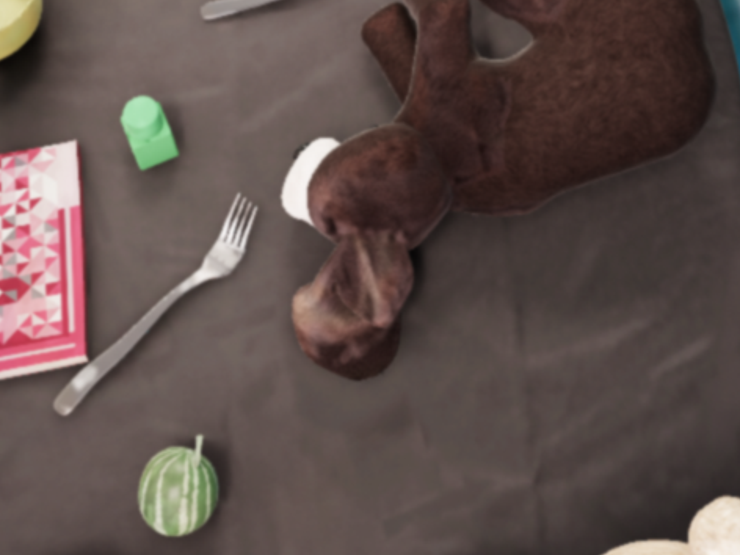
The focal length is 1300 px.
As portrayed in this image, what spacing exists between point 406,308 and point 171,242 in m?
0.177

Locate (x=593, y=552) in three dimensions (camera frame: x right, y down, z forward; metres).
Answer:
(0.139, 0.171, 0.819)

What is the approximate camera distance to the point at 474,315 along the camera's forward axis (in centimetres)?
89.4

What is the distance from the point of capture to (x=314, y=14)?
3.326ft

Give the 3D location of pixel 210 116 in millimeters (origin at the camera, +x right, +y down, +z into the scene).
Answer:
(-120, -121, 979)

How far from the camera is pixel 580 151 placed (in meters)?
0.843

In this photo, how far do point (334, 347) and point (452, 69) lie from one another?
0.203 meters

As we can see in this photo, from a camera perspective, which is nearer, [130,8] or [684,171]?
[684,171]

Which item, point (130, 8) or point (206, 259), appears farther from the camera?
point (130, 8)

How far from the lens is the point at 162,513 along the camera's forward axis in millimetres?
805

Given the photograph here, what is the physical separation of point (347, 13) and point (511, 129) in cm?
23.3

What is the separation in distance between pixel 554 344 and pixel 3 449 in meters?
0.374

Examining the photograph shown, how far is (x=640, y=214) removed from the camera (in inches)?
36.17

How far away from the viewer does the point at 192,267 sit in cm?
92.5

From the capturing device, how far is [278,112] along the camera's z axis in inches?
38.45

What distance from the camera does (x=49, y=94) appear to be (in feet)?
3.273
